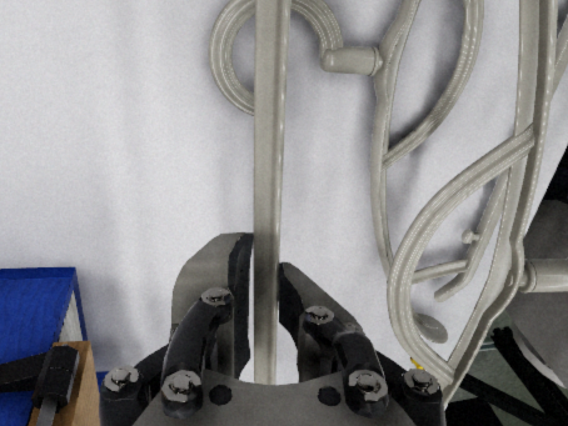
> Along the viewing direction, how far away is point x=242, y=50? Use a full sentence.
The distance between the lens and point x=242, y=50 is 7.9 inches.
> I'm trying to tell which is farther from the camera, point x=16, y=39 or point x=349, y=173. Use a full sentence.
Of the pair point x=16, y=39 and point x=349, y=173, the one farther out is point x=349, y=173.
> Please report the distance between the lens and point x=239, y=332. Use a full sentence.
Point x=239, y=332 sits 6.4 inches from the camera.
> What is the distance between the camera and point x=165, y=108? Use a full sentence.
Point x=165, y=108 has a depth from the camera of 8.2 inches.
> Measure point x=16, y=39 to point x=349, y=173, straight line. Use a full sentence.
The segment joining point x=16, y=39 and point x=349, y=173 has a length of 7.3 inches.
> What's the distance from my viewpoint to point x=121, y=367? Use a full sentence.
Looking through the camera, point x=121, y=367 is about 4.5 inches away.
